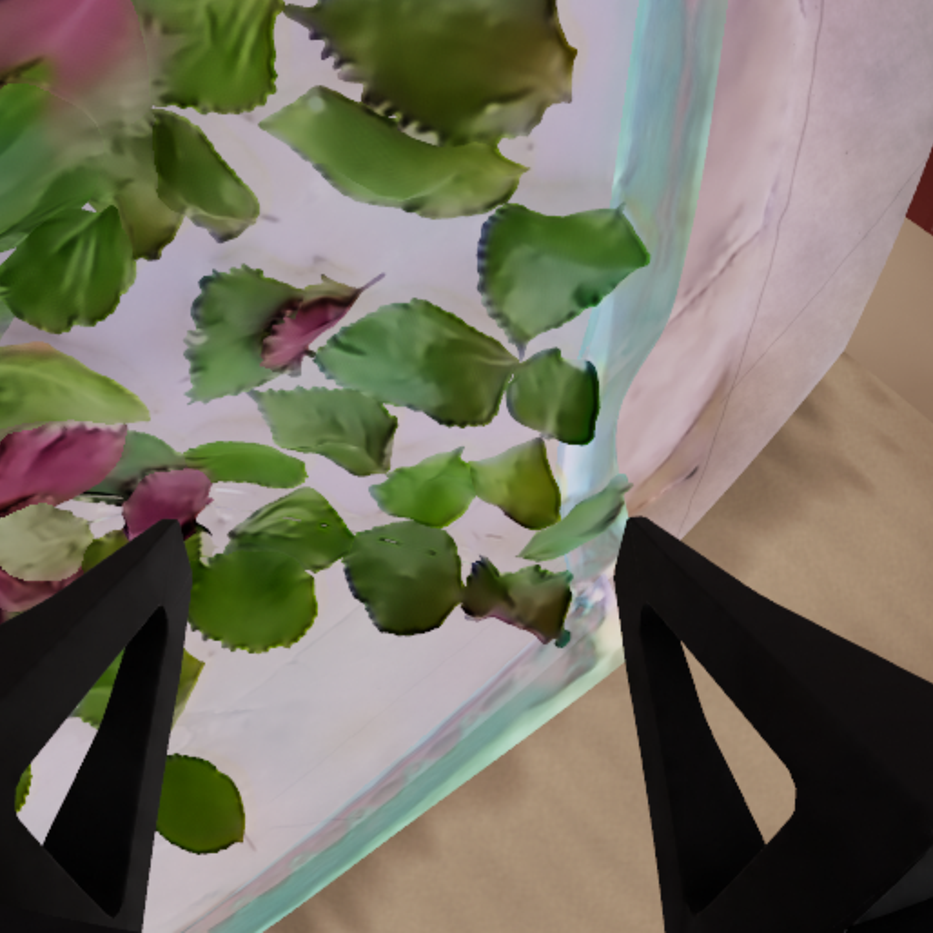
**Question:** Is the spot at 414,84 within a radius of 0.07 m around the gripper fingertips? True or false?
**Answer:** False

**Question:** Is the gripper going to be short of the toothed olive leaf @ 472,42 even after moving 0.23 m in the direction it points? True or false?
**Answer:** False

**Question:** Which way should the end effector shift to line up with the small dark leaf @ 538,398, left or right?
**Answer:** right

**Question:** Which way must you shift to be aligned with the toothed olive leaf @ 472,42: left or right?
**Answer:** right

**Question:** In gripper-forward terms, how far away is the dark round leaf @ 394,601 from the tips? Report lengths in meters. Leave out the unit.
**Answer:** 0.22

